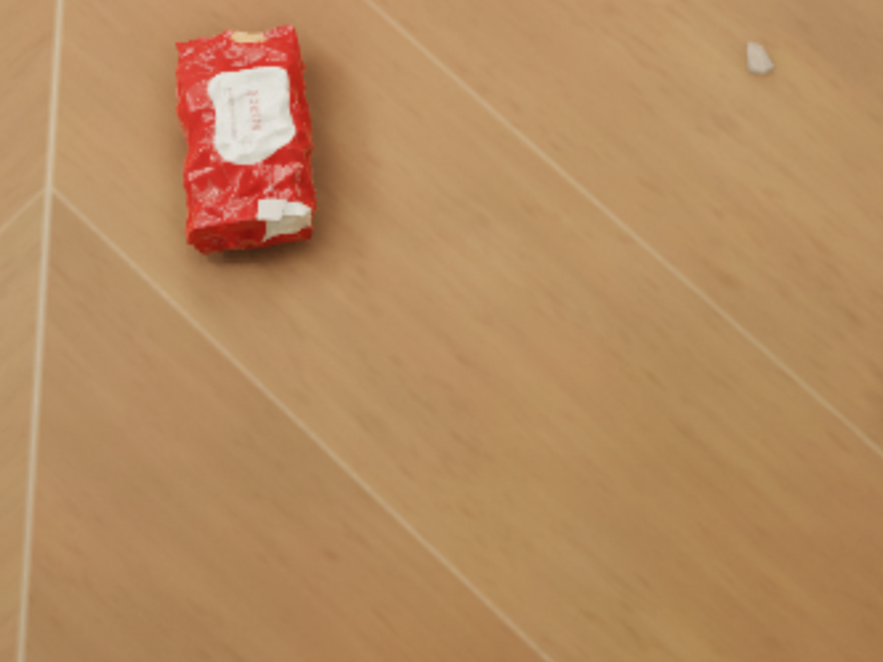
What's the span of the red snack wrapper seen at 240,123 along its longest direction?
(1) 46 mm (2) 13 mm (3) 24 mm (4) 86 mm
4
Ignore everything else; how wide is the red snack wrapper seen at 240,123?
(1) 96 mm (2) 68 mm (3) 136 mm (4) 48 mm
4
